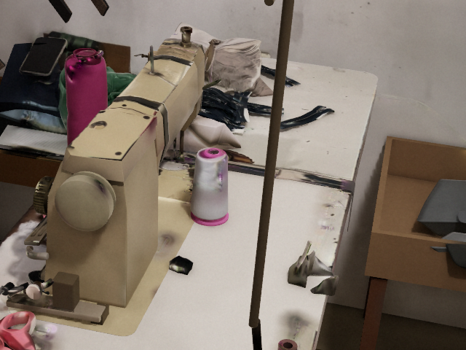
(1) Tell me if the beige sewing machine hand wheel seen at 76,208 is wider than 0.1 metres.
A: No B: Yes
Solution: A
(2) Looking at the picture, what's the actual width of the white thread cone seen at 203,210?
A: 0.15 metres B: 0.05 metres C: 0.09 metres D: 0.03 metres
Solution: B
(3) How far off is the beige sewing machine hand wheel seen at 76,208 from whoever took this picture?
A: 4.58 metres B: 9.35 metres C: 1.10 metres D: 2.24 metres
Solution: C
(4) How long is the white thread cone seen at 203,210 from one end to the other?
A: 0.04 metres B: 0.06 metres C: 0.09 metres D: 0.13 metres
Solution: D
